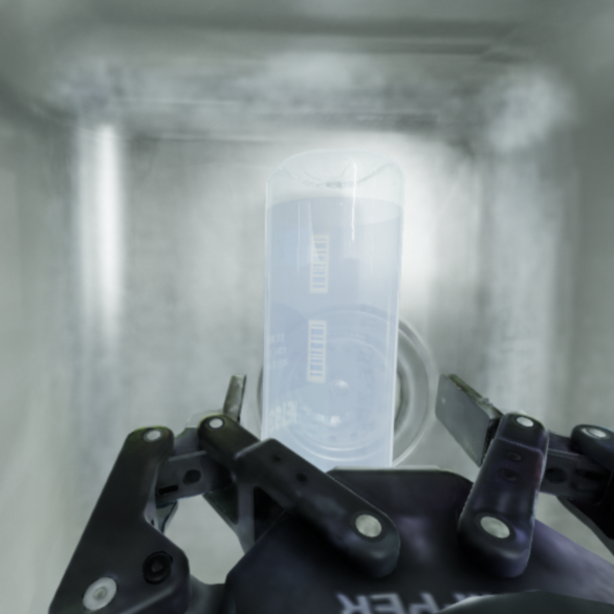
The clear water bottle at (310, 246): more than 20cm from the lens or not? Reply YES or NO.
NO.
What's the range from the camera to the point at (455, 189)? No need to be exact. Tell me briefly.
Looks like 24cm.
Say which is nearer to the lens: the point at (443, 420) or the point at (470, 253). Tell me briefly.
Closer: the point at (443, 420)
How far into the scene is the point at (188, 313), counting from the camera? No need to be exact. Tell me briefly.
I'd say 22cm.
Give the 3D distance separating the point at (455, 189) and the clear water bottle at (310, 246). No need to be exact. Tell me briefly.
Best guess: 13cm.
